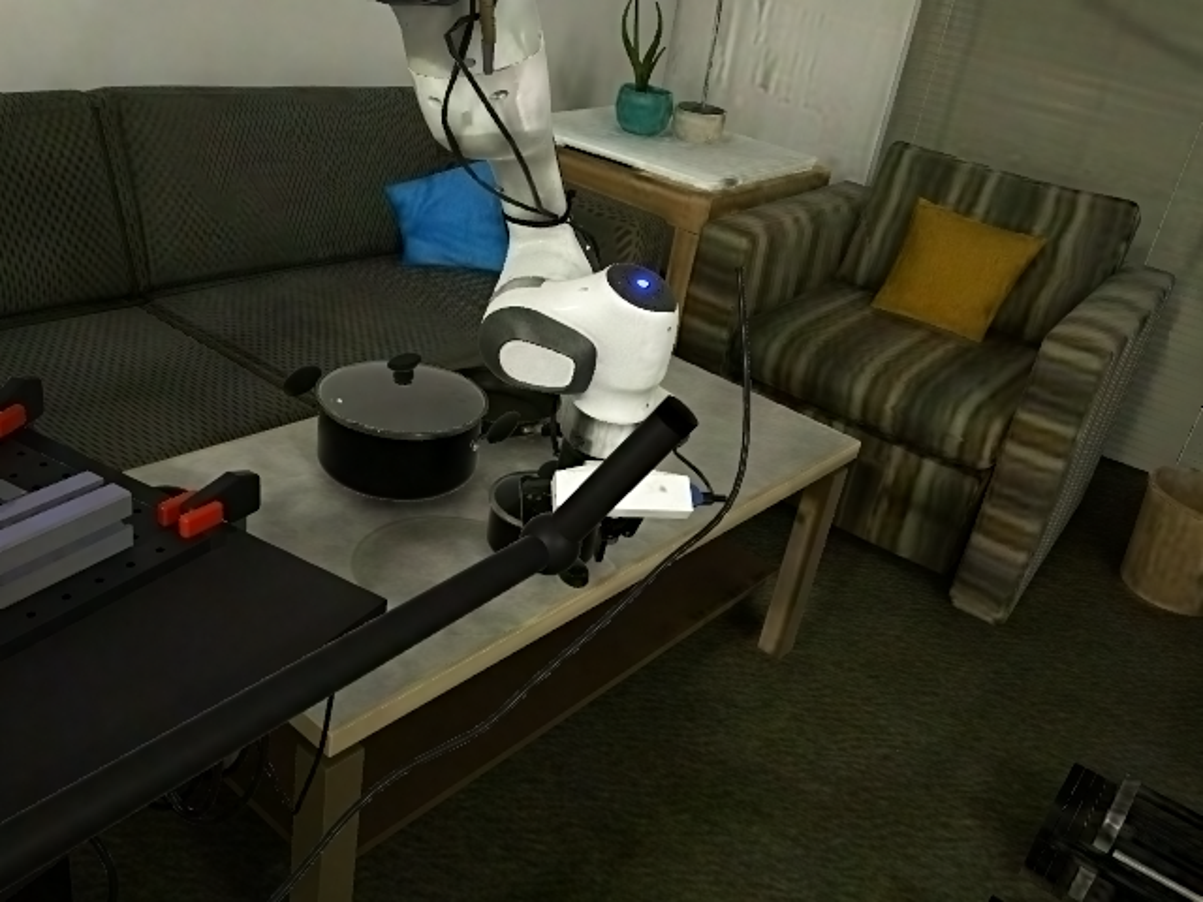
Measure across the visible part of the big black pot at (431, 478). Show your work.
Physical size ≈ 22.0 cm
Edges: (316, 453), (479, 457)
Size in the image = √((479 - 316)² + (457 - 453)²) = 163 px
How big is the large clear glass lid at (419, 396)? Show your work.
Physical size ≈ 23.5 cm
Edges: (314, 396), (486, 396)
Size in the image = 486 - 314 = 172 px
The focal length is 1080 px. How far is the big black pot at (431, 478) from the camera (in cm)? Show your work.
Depth = focal length × physical size / size in the image = 1080 × 22.0 / 163 = 145.8 cm
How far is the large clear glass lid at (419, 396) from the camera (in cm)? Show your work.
Depth = focal length × physical size / size in the image = 1080 × 23.5 / 172 = 147.6 cm
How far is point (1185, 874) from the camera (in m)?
1.546
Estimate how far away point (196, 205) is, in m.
2.065
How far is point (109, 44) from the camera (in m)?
2.056
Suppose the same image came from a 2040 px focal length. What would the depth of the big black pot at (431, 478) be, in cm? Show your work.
Depth = focal length × physical size / size in the image = 2040 × 22.0 / 163 = 275.3 cm
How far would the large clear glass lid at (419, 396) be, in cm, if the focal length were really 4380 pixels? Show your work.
Depth = focal length × physical size / size in the image = 4380 × 23.5 / 172 = 598.4 cm
